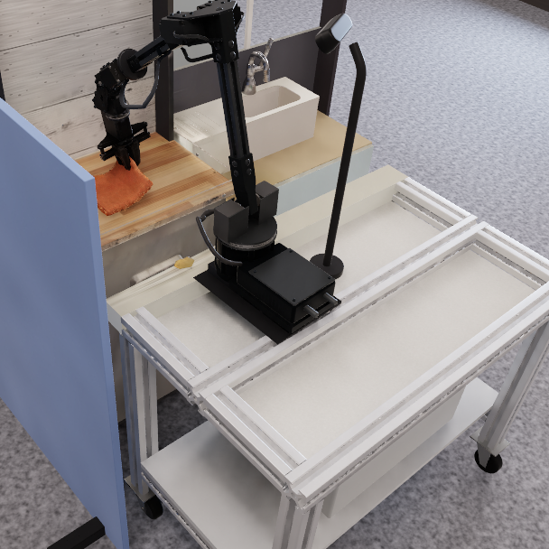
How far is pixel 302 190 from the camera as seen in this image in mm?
1566

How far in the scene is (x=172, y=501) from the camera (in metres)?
1.220

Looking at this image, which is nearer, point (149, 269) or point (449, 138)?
point (149, 269)

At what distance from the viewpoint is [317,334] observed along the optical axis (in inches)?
42.68

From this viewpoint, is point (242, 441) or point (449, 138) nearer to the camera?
point (242, 441)

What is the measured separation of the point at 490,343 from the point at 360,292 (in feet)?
0.708

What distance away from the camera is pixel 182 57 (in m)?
2.140

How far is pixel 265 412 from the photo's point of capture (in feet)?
3.276

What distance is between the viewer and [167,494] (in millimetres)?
1222

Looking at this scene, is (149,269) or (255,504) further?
(149,269)

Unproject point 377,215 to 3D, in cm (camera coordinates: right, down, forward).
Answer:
(19.6, -11.1, 138.7)

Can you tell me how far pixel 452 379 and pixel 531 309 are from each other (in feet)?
0.788

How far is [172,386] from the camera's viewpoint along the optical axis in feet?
5.213

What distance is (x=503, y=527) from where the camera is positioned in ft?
4.747

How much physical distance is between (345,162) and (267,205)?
0.442 ft

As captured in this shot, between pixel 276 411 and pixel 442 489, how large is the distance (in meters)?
0.666

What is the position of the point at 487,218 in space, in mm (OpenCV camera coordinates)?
(665, -173, 2288)
